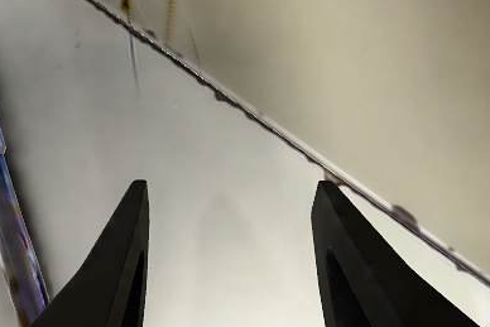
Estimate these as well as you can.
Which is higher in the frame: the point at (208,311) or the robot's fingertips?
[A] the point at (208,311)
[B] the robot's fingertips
B
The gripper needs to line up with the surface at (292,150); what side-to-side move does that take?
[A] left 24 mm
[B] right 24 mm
B
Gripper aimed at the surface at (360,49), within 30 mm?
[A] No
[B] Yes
A
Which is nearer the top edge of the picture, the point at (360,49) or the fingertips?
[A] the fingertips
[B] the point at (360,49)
B
